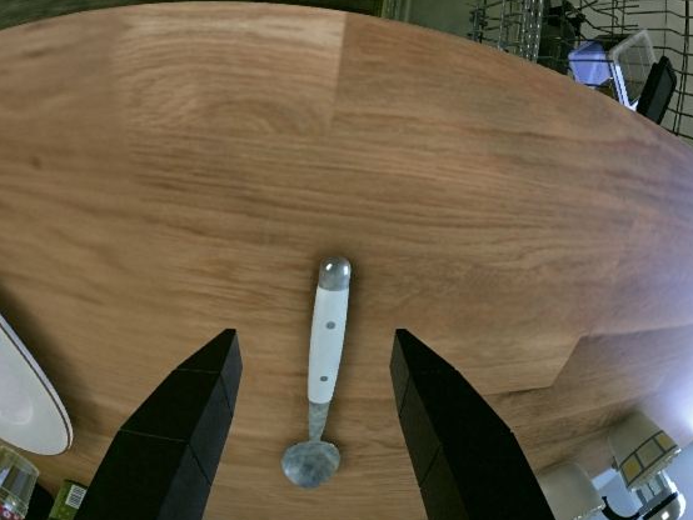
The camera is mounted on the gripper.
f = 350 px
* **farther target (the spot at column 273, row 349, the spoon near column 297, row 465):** the spoon near column 297, row 465
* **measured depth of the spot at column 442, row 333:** 18.7 cm
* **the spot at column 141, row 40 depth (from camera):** 10.2 cm
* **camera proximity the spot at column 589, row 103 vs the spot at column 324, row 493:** the spot at column 589, row 103
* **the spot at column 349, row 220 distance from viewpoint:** 14.9 cm
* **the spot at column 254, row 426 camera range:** 21.4 cm
